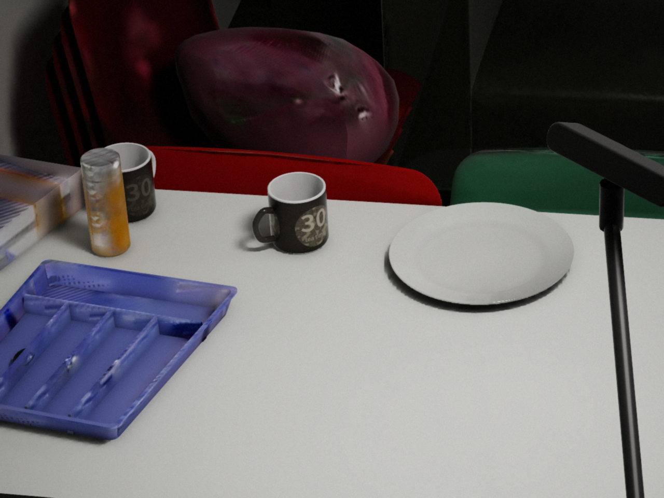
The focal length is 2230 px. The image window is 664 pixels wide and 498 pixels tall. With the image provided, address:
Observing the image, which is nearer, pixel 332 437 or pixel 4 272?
pixel 332 437

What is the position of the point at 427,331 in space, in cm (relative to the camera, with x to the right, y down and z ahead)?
(13.1, 11.3, 305.5)

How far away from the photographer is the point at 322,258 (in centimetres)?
322.4

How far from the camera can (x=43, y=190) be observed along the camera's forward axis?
3.30 meters

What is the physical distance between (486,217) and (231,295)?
41.8 cm

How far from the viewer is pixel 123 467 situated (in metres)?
2.84

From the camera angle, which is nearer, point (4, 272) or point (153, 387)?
point (153, 387)

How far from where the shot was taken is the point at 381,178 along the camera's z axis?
3362 millimetres

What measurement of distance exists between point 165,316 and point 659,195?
1.12m

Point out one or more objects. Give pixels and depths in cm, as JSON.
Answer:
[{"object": "large white plate", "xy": [484, 237], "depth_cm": 323.7}, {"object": "blue tray", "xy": [129, 333], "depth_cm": 308.6}, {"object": "black mug", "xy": [294, 202], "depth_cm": 318.4}]

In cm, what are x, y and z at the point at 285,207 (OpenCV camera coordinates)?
(-6.6, -6.0, 319.2)

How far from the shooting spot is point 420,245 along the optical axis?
10.555 feet

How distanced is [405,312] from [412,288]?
59mm

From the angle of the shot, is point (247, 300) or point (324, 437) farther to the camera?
point (247, 300)

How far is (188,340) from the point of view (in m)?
3.06

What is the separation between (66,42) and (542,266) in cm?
98.2

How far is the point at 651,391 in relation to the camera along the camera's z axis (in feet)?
9.56

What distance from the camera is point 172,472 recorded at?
282.3cm
